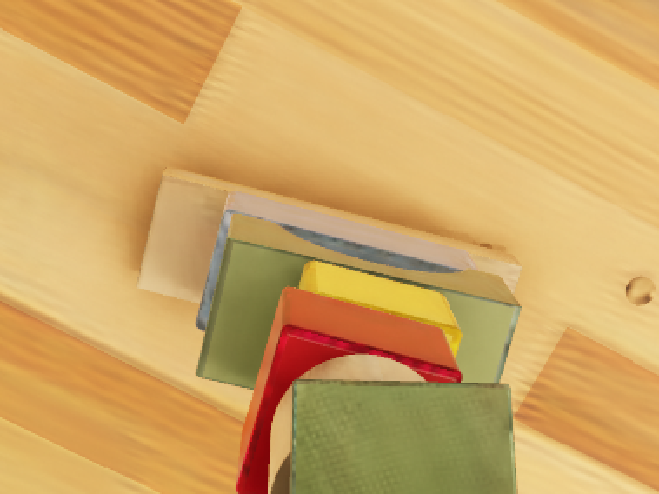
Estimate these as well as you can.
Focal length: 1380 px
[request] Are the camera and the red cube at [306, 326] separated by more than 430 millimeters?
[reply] Nope
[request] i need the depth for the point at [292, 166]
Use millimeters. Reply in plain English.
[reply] 343 millimeters, roughly.
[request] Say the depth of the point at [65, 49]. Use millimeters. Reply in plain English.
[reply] 336 millimeters or so.
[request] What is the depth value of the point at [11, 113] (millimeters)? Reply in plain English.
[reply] It's 338 millimeters away.
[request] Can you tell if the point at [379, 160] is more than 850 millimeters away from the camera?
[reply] Nope
